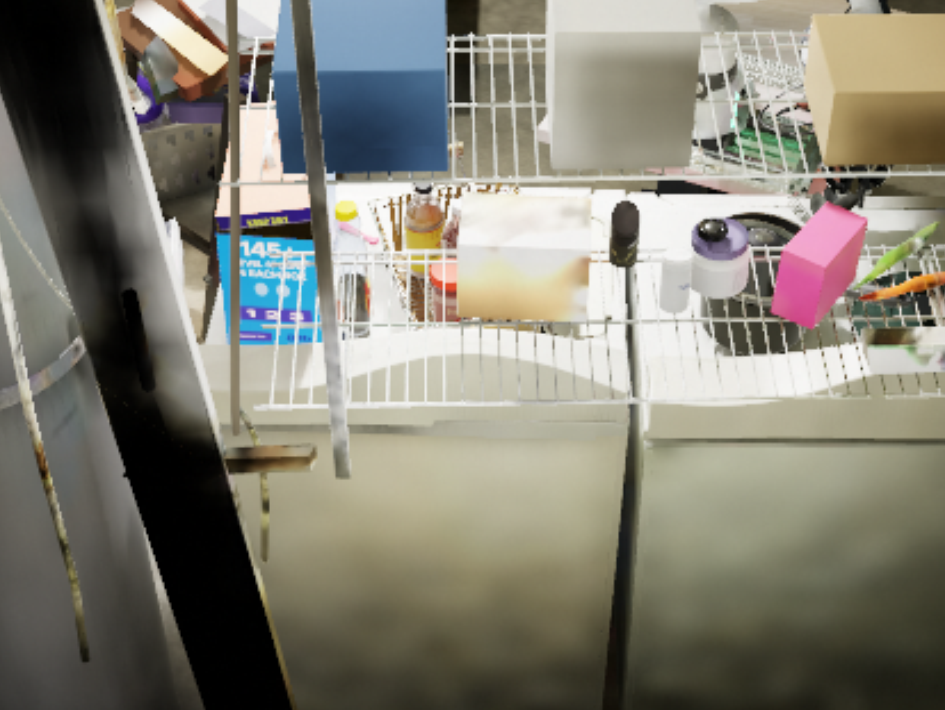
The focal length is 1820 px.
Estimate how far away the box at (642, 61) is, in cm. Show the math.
True size ≈ 18.8 cm
Opposite edges: (545, 61), (698, 61)
Size in pixels = 698 - 545 = 153 px
Depth = focal length * true size / size in pixels = 1820 * 18.8 / 153 = 223.6 cm
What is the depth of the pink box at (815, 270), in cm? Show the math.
True size ≈ 17.4 cm
Opposite edges: (795, 321), (841, 208)
Size in pixels = sqrt((841 - 795)^2 + (321 - 208)^2) = 122 px
Depth = focal length * true size / size in pixels = 1820 * 17.4 / 122 = 259.6 cm
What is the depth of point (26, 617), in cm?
295.2
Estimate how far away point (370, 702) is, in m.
3.324
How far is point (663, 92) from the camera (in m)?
2.149
